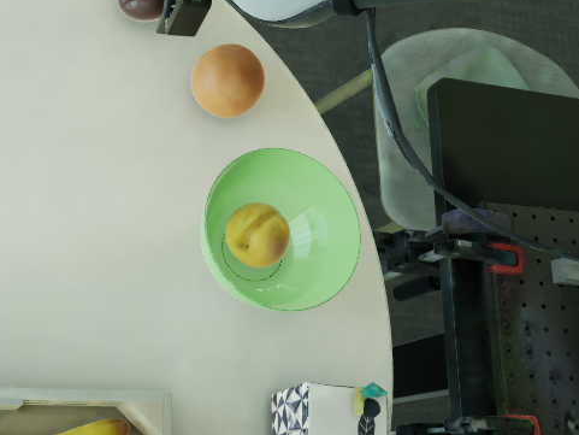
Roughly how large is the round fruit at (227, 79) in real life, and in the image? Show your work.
Actual span ≈ 7.3 cm
Edge pixels: (201, 107), (253, 54)
Span in pixels = sqrt((253 - 201)^2 + (107 - 54)^2) = 74 px
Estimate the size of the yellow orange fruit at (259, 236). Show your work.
Actual span ≈ 6.2 cm
Edge pixels: (234, 211), (281, 258)
Span in pixels = sqrt((281 - 234)^2 + (258 - 211)^2) = 66 px
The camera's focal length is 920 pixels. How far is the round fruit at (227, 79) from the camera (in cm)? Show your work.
Distance from the camera = focal length * actual span / span in pixels = 920 * 7.3 / 74 = 90.8 cm
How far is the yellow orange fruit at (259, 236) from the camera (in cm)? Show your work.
Distance from the camera = focal length * actual span / span in pixels = 920 * 6.2 / 66 = 86.4 cm
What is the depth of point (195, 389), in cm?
84.8
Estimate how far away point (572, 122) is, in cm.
111.1
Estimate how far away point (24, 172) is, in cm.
85.7
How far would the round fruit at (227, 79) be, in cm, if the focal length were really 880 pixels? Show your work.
Distance from the camera = focal length * actual span / span in pixels = 880 * 7.3 / 74 = 86.8 cm
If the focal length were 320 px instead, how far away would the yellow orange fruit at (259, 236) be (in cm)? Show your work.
Distance from the camera = focal length * actual span / span in pixels = 320 * 6.2 / 66 = 30.1 cm
